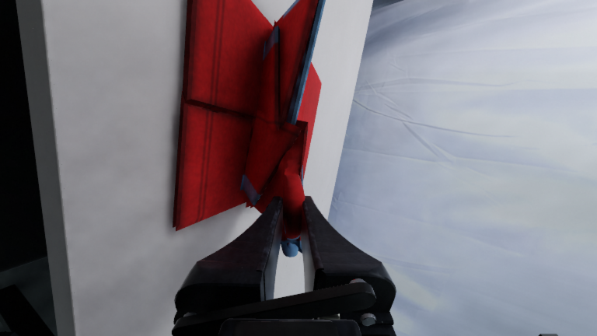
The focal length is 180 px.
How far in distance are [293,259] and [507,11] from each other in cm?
106.8

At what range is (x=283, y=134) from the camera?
0.419 ft

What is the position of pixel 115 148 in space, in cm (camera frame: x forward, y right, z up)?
(8.8, -9.0, 1.0)

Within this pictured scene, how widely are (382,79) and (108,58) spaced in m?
0.879

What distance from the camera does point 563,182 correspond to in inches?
22.59

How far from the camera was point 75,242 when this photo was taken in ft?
0.272

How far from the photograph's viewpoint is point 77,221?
3.23 inches

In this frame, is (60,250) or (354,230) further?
(354,230)

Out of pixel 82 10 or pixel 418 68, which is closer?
pixel 82 10

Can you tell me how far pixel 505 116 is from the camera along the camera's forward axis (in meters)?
0.609

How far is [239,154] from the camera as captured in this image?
0.158 m

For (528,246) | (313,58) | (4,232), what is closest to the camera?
(313,58)

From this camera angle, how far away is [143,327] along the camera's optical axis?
122mm

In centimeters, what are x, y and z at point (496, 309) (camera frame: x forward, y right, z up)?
(69.1, 75.6, -53.9)

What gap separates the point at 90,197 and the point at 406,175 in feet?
2.808

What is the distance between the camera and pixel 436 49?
0.697 meters

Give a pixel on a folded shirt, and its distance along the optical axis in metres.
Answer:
(250, 139), 0.161 metres

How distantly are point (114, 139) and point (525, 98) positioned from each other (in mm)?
990
